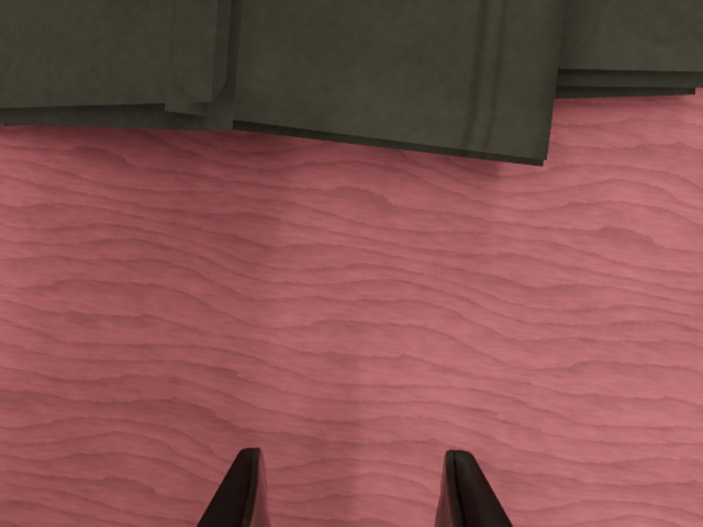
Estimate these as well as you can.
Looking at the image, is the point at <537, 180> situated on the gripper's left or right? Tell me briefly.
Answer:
Right for the point at <537, 180>.
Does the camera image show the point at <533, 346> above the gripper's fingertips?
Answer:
Yes.
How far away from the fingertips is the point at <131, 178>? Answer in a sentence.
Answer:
The fingertips are 98 millimetres from the point at <131, 178>.
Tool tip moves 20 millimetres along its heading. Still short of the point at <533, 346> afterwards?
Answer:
yes
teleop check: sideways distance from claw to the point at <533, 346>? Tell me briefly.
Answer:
44 millimetres right or so.
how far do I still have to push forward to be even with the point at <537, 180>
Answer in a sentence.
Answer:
The point at <537, 180> is 79 millimetres ahead.
